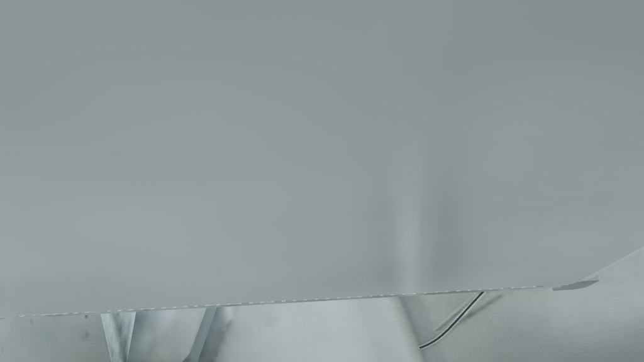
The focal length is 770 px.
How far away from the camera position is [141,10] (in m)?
0.241

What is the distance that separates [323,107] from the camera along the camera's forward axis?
0.316m

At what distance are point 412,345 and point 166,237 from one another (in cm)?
111.2

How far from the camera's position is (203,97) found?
0.977 ft

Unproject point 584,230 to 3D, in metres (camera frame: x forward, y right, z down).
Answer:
(0.531, 0.181, 0.034)

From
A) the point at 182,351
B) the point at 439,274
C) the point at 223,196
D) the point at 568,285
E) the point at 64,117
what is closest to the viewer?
the point at 64,117

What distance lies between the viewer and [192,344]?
51.16 inches

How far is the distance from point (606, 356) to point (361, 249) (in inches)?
46.39

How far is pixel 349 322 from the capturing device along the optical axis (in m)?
1.528

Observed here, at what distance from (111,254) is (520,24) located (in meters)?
0.302

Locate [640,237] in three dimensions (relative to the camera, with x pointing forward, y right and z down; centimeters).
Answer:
(56.2, 23.2, 4.1)

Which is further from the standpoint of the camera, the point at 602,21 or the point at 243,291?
the point at 243,291

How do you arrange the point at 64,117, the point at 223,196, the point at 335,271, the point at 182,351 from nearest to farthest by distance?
the point at 64,117, the point at 223,196, the point at 335,271, the point at 182,351

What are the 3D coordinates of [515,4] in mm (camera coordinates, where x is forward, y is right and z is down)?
(259, 65, -59)

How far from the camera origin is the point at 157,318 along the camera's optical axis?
1.337 meters

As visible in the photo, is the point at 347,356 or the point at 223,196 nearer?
the point at 223,196

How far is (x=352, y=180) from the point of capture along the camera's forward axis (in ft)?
1.304

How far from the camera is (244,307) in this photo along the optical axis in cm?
153.1

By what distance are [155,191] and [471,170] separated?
0.162 metres

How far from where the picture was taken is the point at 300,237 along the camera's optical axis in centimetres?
48.0

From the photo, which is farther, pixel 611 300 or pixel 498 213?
pixel 611 300

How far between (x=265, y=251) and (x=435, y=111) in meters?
0.205

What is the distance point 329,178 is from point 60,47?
6.66 inches
